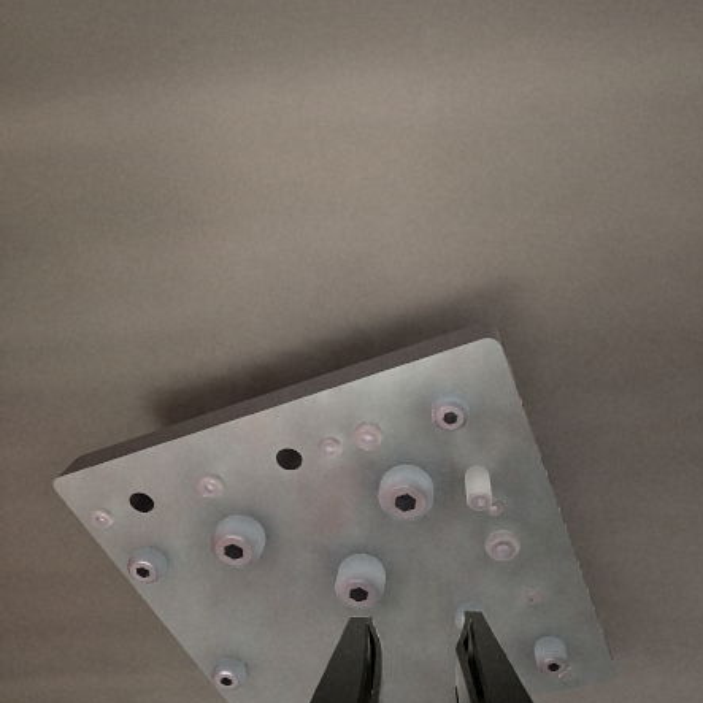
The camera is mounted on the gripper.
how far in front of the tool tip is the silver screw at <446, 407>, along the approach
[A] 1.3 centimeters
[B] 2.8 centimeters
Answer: [B] 2.8 centimeters
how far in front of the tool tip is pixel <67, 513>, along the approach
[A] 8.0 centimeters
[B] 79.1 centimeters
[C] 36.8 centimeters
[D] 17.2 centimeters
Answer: [A] 8.0 centimeters
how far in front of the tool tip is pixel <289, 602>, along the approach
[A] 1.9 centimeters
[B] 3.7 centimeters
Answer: [B] 3.7 centimeters
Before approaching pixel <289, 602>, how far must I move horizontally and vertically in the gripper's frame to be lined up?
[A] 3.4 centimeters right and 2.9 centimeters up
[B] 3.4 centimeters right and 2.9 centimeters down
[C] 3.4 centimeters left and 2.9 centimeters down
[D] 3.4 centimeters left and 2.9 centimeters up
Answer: [C] 3.4 centimeters left and 2.9 centimeters down
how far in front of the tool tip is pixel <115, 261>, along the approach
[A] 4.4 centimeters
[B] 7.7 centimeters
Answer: [B] 7.7 centimeters
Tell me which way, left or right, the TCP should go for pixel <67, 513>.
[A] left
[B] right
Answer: [A] left
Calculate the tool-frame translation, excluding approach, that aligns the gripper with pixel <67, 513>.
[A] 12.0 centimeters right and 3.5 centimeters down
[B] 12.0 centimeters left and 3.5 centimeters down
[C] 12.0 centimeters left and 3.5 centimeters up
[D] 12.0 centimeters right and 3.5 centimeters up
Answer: [B] 12.0 centimeters left and 3.5 centimeters down
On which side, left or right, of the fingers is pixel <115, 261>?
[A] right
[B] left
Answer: [B] left
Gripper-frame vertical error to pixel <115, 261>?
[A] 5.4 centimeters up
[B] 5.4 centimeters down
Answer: [A] 5.4 centimeters up
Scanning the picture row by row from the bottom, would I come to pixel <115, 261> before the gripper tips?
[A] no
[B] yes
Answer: [A] no
